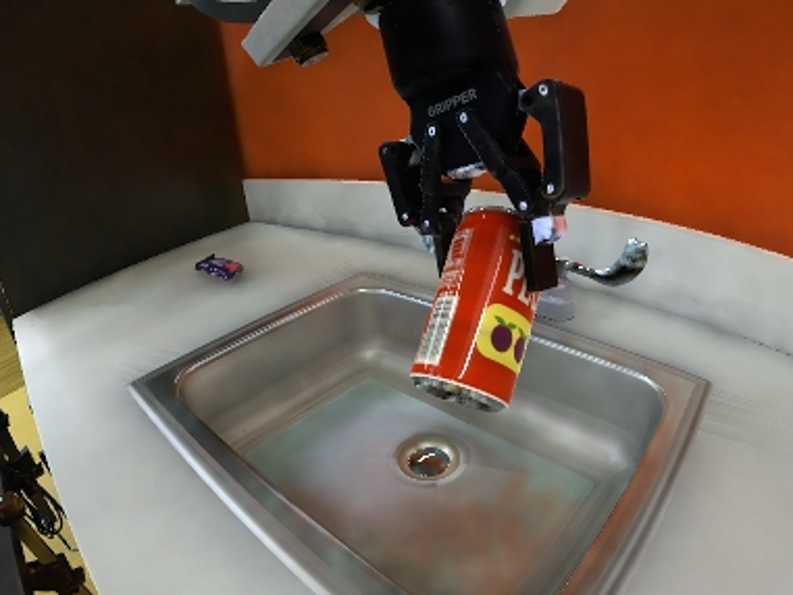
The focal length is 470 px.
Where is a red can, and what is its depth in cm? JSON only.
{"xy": [461, 360], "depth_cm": 21.9}
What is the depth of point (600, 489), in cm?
39.9
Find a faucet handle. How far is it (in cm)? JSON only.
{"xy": [610, 275], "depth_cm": 40.4}
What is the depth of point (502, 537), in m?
0.38
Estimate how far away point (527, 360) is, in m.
0.47
